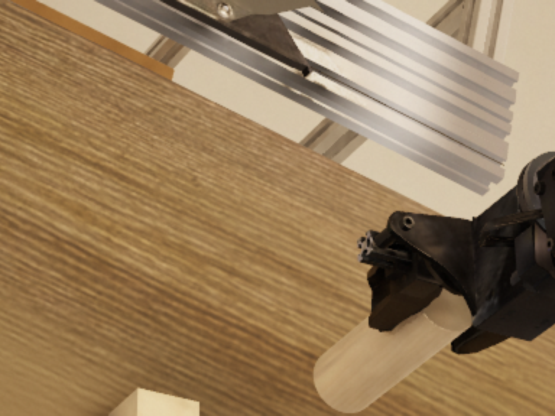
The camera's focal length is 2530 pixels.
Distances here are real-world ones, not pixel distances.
Pixel (x=16, y=7) lies at a distance from pixel (x=187, y=163) of about 10.7 centimeters.
The estimated depth of pixel (x=187, y=163) from the camera is 117.1 centimeters.
From the viewpoint of this photo, pixel (x=81, y=137) is 114.8 centimeters away.
Along the camera's viewing axis, pixel (x=203, y=279) is 114.5 centimeters out.
